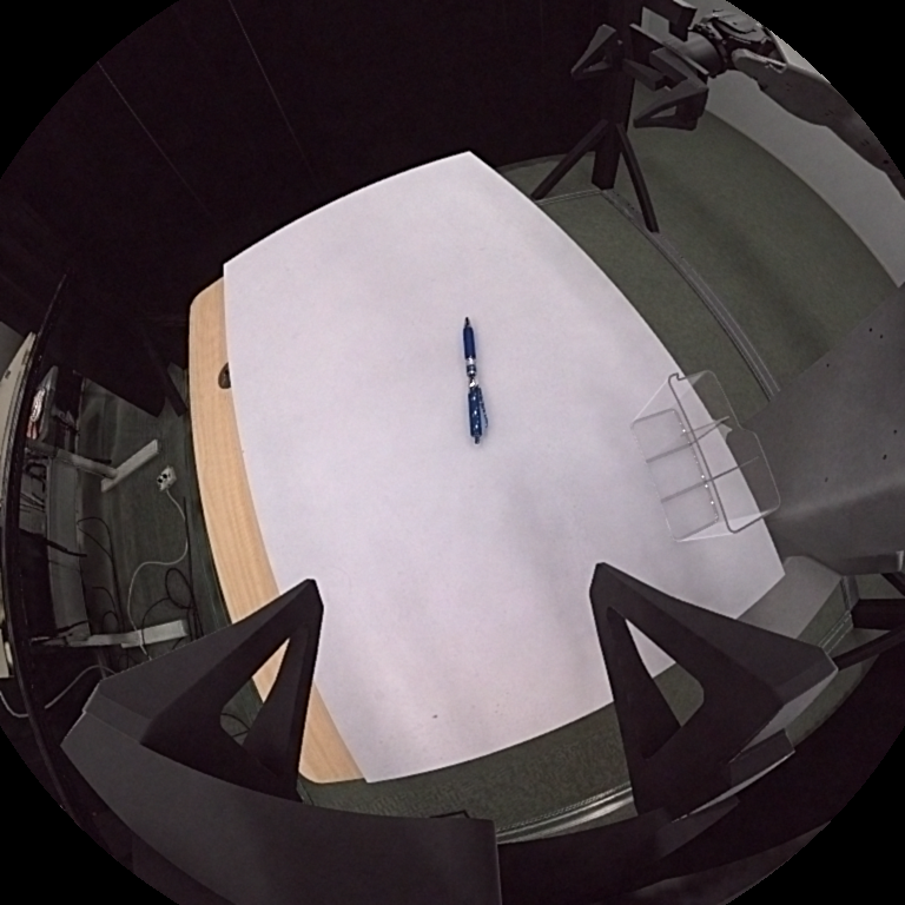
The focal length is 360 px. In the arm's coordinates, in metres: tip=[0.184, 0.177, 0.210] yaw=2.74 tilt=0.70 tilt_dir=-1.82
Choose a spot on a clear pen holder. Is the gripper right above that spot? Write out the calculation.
Clear pen holder: pixel (718, 469)
Where the gripper would land: (485, 569)
Gap right in the picture: about 0.226 m
Gap up in the picture: about 0.069 m
Picture right, in the arm's axes = (cos(yaw), sin(yaw)) = (cos(2.74), sin(2.74)) = (-0.920, 0.391)
Picture up, in the arm's axes = (-sin(yaw), cos(yaw)) = (-0.391, -0.920)
Move = gap right * picture right + gap up * picture up = 0.226 * (-0.920, 0.391) + 0.069 * (-0.391, -0.920) = (-0.235, 0.025) m
Goal = tip + move = (0.184, 0.177) + (-0.235, 0.025) = (-0.051, 0.202) m
Length of the move = sqrt((-0.235)^2 + 0.025^2) = 0.236 m
Lined up (within 0.02 m)? 0.236 >= 0.02, so no
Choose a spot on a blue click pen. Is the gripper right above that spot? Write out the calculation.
Blue click pen: pixel (469, 352)
Where the gripper would land: (485, 569)
Gap right in the picture: about -0.005 m
Gap up in the picture: about 0.214 m
Picture right, in the arm's axes = (cos(yaw), sin(yaw)) = (cos(2.74), sin(2.74)) = (-0.920, 0.391)
Picture up, in the arm's axes = (-sin(yaw), cos(yaw)) = (-0.391, -0.920)
Move = gap right * picture right + gap up * picture up = -0.005 * (-0.920, 0.391) + 0.214 * (-0.391, -0.920) = (-0.079, -0.199) m
Goal = tip + move = (0.184, 0.177) + (-0.079, -0.199) = (0.105, -0.022) m
Length of the move = sqrt((-0.079)^2 + (-0.199)^2) = 0.214 m
Lined up (within 0.02 m)? 0.214 >= 0.02, so no
